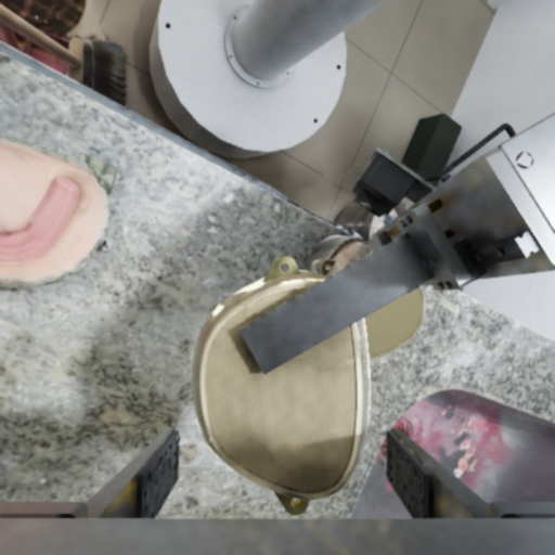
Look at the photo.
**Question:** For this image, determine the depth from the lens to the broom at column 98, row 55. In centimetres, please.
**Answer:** 105.0 centimeters

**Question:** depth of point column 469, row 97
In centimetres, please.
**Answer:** 158.8 centimeters

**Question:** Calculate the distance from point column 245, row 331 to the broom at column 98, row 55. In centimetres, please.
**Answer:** 113.6 centimeters

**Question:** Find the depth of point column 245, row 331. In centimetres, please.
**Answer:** 18.8 centimeters

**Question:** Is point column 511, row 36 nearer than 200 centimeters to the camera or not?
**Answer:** yes

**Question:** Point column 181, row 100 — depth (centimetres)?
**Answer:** 100.1 centimeters

